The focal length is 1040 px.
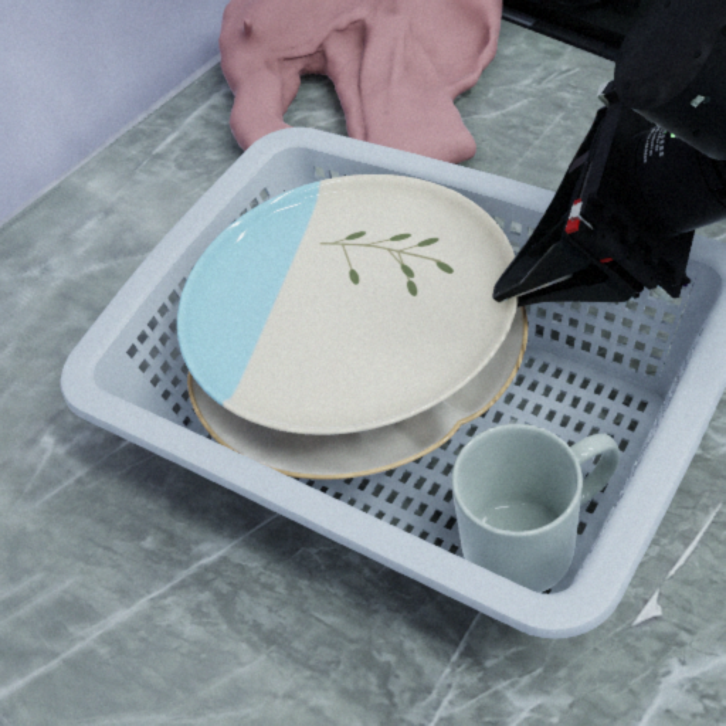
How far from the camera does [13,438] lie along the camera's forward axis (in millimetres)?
747

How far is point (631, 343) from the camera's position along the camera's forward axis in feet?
2.233

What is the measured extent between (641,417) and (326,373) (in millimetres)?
220

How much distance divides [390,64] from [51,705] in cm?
56.9

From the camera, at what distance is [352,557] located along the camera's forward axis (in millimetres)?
655

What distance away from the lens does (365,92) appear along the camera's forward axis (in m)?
0.883

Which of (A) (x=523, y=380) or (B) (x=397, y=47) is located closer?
(A) (x=523, y=380)

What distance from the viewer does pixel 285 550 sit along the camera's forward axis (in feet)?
2.178

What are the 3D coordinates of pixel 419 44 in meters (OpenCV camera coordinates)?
(0.049, -0.278, 0.911)

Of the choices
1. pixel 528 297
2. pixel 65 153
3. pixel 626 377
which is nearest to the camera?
pixel 528 297

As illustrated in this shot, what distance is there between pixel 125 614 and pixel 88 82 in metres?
0.510

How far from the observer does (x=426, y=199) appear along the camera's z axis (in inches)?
26.70

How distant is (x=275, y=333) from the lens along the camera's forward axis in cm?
63.2

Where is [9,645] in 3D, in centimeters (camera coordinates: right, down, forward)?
(-22.0, 17.6, 64.9)

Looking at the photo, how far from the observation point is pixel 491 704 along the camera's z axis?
588 mm

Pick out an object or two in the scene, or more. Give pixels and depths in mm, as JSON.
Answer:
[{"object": "mug", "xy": [526, 514], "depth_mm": 646}]

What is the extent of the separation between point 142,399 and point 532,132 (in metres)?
0.405

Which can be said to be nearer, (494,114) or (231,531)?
(231,531)
